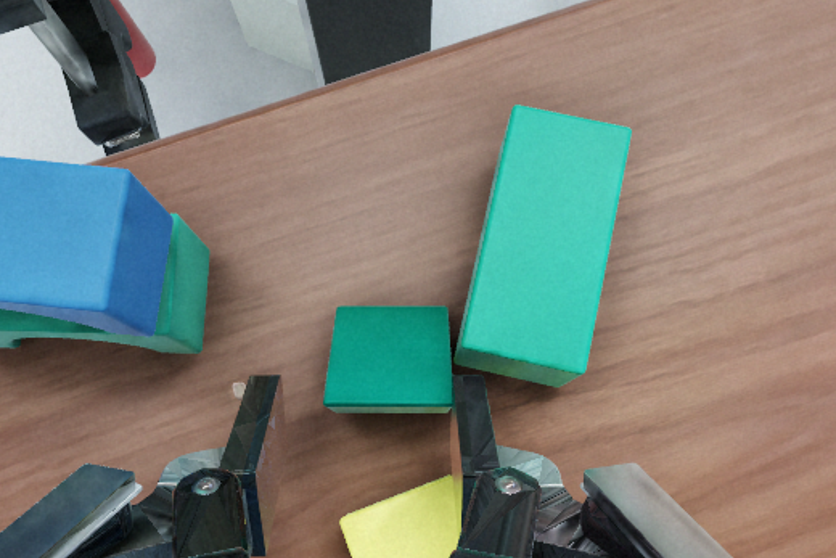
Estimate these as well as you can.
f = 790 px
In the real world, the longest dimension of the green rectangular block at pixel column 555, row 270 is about 6.3 cm.
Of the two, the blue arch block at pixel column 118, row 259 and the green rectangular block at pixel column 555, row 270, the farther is the green rectangular block.
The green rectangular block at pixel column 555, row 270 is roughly 2.9 cm across.
